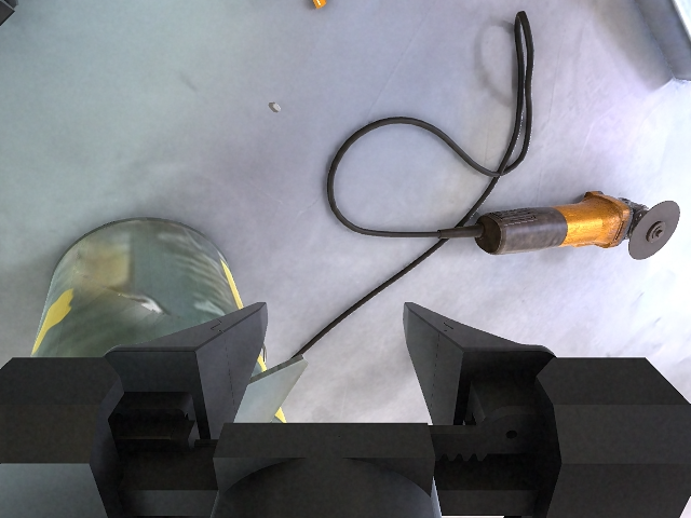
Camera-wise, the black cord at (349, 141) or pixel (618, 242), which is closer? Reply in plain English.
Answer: Of the black cord at (349, 141) and pixel (618, 242), the shallower in depth is the black cord at (349, 141).
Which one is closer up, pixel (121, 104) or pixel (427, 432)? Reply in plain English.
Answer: Between pixel (121, 104) and pixel (427, 432), the one closer to the camera is pixel (427, 432).
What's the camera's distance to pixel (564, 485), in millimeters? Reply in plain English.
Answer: Measured from the camera, pixel (564, 485) is 105 mm away.
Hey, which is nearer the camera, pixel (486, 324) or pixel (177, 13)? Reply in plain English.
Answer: Depth-wise, of pixel (486, 324) and pixel (177, 13), the nearer is pixel (177, 13).
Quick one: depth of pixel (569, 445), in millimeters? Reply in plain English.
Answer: From the lens, pixel (569, 445) is about 103 mm away.
